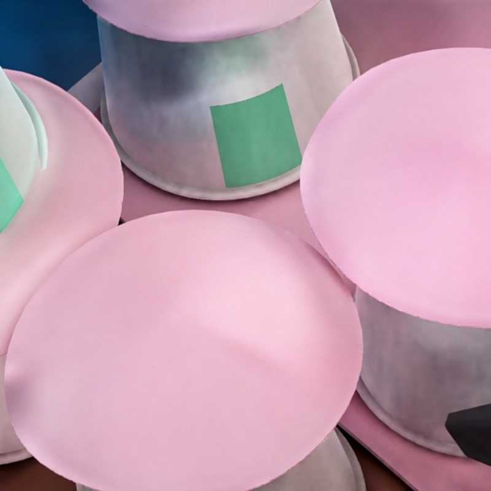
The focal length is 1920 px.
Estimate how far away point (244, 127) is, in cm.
49.6
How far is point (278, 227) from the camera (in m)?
0.426
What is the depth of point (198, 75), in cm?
48.0
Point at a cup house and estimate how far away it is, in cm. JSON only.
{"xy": [212, 395], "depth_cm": 39.4}
